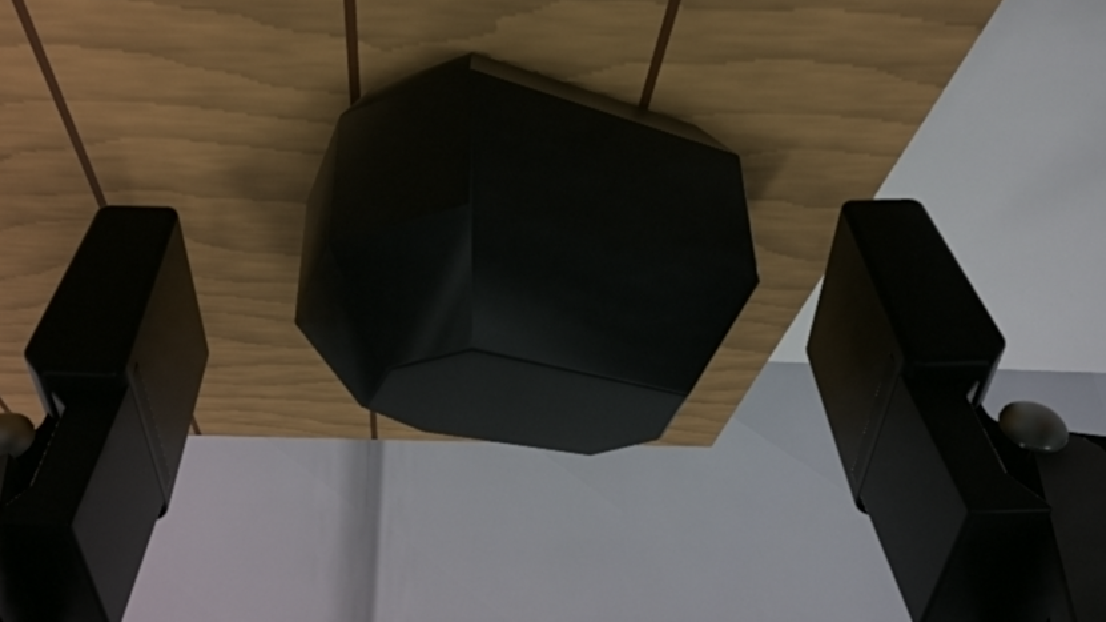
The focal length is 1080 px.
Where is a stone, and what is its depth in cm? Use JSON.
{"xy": [479, 217], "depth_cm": 8.1}
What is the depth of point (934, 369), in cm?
7.8
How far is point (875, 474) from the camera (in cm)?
8.5
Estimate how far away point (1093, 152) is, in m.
0.32
